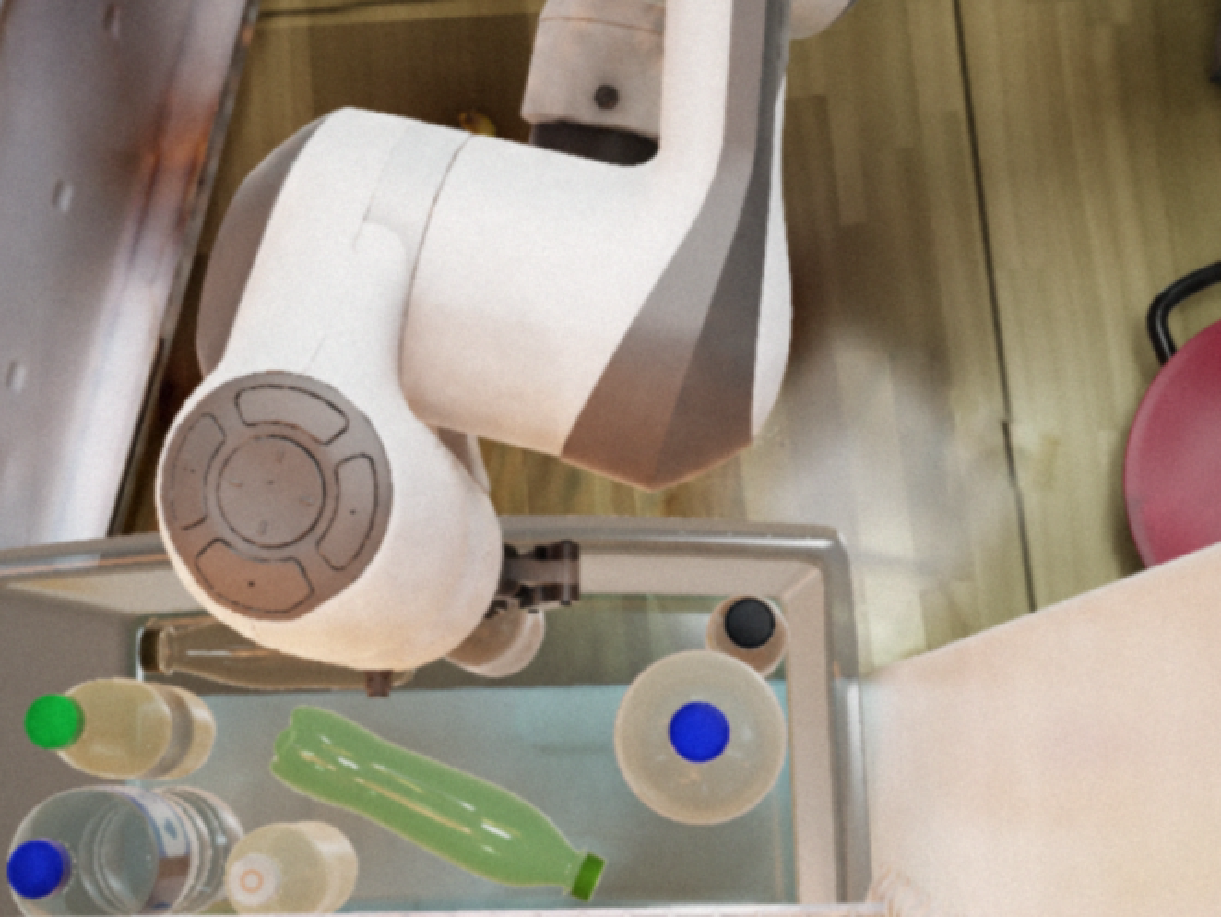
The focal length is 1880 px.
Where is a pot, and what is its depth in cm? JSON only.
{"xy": [1162, 309], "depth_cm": 132.2}
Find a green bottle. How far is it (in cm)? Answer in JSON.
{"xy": [487, 834], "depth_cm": 120.3}
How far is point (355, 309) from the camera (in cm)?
55.7
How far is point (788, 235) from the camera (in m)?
1.415
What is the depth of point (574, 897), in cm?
121.9
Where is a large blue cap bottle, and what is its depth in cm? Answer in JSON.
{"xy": [694, 786], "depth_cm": 96.7}
